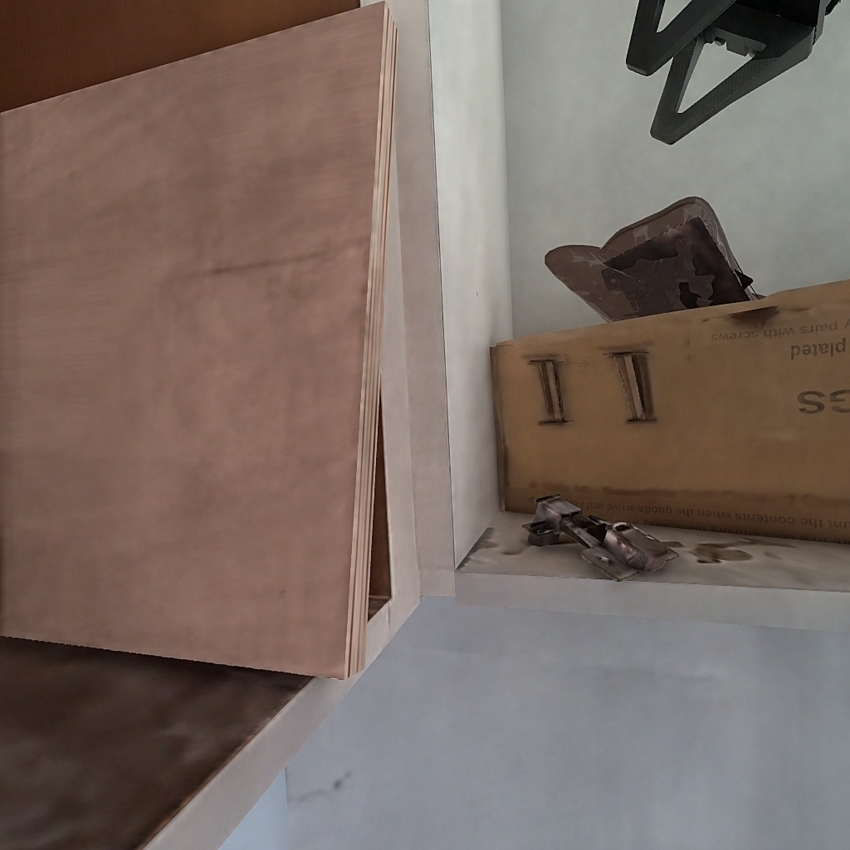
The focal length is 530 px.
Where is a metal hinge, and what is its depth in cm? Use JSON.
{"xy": [625, 543], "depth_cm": 28.2}
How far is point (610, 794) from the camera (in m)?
0.561
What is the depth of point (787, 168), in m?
0.469
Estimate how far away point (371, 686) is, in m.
0.639
